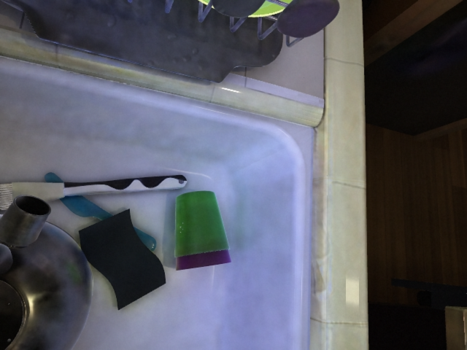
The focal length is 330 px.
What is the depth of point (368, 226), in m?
1.587
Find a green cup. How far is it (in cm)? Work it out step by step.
Position in the image: (191, 230)
Endpoints: (193, 191), (202, 252)
Size in the image = √((202 - 193)² + (252 - 191)²) = 62 px
True size ≈ 8.3 cm
Depth = focal length · true size / size in the image = 330 · 8.3 / 62 = 44.2 cm
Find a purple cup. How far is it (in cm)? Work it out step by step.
Position in the image: (217, 259)
Endpoints: (176, 263), (230, 255)
Size in the image = √((230 - 176)² + (263 - 255)²) = 55 px
True size ≈ 7.3 cm
Depth = focal length · true size / size in the image = 330 · 7.3 / 55 = 43.8 cm
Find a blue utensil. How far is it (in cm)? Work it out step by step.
Position in the image: (80, 201)
Endpoints: (80, 216), (90, 200)
Size in the image = √((90 - 80)² + (216 - 200)²) = 19 px
True size ≈ 2.4 cm
Depth = focal length · true size / size in the image = 330 · 2.4 / 19 = 41.7 cm
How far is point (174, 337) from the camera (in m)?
0.465
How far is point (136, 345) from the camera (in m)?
0.445
